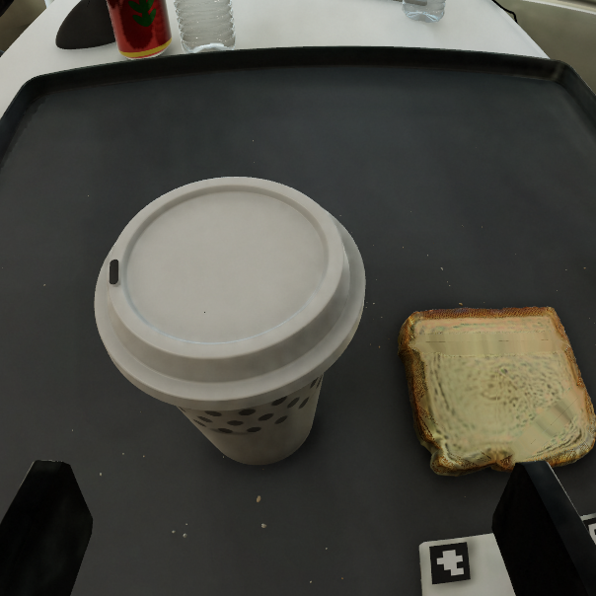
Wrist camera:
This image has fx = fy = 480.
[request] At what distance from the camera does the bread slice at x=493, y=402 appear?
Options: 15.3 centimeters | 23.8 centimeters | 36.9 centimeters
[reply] 23.8 centimeters
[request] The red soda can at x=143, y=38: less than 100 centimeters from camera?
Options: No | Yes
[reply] Yes
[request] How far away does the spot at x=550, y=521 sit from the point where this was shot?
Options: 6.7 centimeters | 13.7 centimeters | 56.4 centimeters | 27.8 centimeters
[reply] 6.7 centimeters
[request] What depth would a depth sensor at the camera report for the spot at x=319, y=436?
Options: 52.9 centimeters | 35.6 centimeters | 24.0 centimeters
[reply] 24.0 centimeters
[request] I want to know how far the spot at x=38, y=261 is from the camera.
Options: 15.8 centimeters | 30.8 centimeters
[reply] 30.8 centimeters
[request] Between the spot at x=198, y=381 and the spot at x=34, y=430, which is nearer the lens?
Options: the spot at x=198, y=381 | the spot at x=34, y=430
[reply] the spot at x=198, y=381
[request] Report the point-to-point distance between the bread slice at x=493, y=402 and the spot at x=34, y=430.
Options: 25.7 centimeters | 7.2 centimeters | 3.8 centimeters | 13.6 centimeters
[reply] 25.7 centimeters
